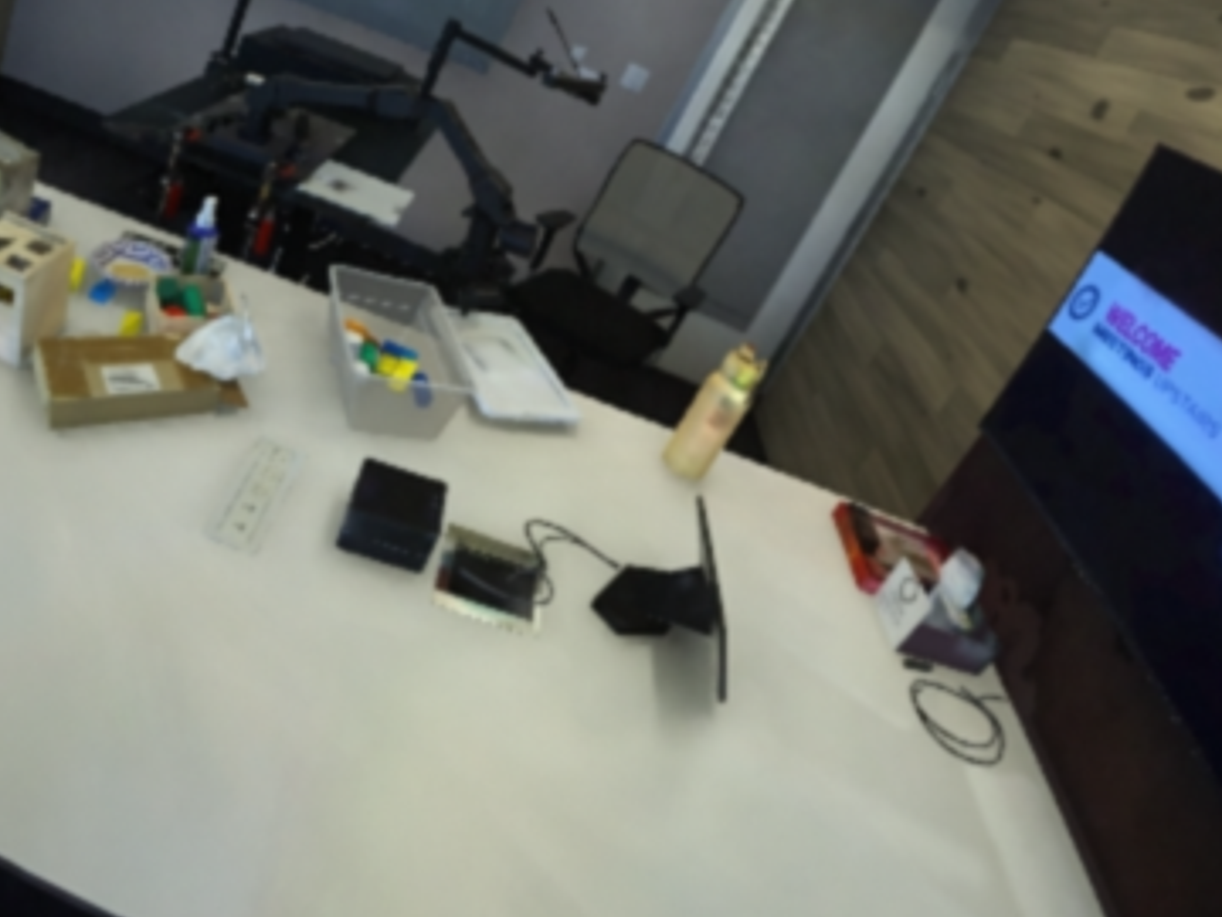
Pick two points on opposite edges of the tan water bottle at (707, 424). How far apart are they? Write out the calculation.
Real size ≈ 20.2 cm
Opposite edges: (677, 474), (733, 384)
Apparent size = √((733 - 677)² + (474 - 384)²) = 106 px
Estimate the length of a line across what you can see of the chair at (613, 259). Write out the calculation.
Real size ≈ 57.5 cm
Opposite edges: (552, 211), (685, 315)
Apparent size = √((685 - 552)² + (315 - 211)²) = 169 px
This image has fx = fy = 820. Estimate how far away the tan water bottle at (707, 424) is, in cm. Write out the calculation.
Distance = focal length × real size / apparent size = 820 × 20.2 / 106 = 156.3 cm
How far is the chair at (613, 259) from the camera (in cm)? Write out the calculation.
Distance = focal length × real size / apparent size = 820 × 57.5 / 169 = 279.0 cm
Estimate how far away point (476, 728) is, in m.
0.832
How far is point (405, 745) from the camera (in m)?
0.767
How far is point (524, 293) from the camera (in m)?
2.536
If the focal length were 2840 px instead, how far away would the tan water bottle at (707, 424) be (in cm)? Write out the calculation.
Distance = focal length × real size / apparent size = 2840 × 20.2 / 106 = 541.2 cm
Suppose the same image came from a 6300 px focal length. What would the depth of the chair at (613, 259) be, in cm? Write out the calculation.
Distance = focal length × real size / apparent size = 6300 × 57.5 / 169 = 2143.5 cm
